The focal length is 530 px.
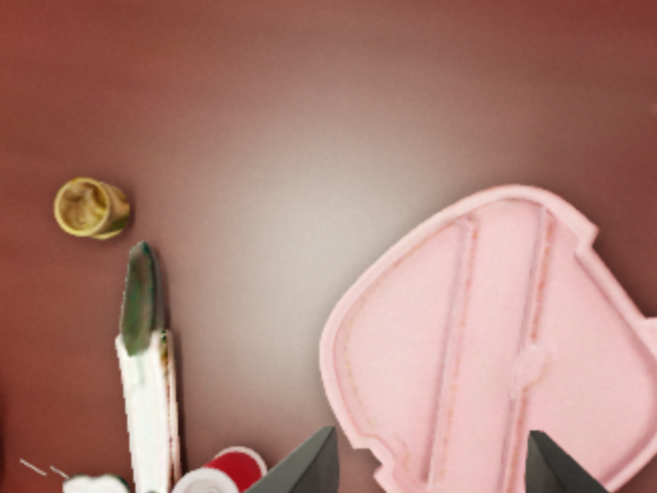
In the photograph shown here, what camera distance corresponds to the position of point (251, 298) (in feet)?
0.680

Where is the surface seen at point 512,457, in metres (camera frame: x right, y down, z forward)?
(0.066, 0.076, 0.177)

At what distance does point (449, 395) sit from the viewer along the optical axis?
18.4cm

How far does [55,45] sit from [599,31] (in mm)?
211

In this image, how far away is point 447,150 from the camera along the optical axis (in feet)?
0.645

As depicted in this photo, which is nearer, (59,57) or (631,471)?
(631,471)

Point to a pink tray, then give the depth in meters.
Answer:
(429, 344), 0.188 meters

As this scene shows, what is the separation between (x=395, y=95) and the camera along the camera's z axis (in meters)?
0.203

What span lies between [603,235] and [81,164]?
0.201 meters

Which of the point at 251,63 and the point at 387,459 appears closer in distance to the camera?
the point at 387,459

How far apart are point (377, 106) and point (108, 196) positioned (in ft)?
0.340

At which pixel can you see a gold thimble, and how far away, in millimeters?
[89,217], 223 millimeters

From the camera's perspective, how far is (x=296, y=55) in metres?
0.214

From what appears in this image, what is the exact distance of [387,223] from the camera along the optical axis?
19.9 cm

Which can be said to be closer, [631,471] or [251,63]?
[631,471]

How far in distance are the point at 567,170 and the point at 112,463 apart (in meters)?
0.204

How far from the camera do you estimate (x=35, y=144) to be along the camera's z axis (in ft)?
0.766

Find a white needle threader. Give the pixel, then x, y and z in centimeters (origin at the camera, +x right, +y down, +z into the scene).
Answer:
(106, 489), at (-8.1, 9.2, 20.9)

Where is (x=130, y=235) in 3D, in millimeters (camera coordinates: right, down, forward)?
(-74, -3, 221)

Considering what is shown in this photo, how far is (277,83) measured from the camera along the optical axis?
0.214 metres
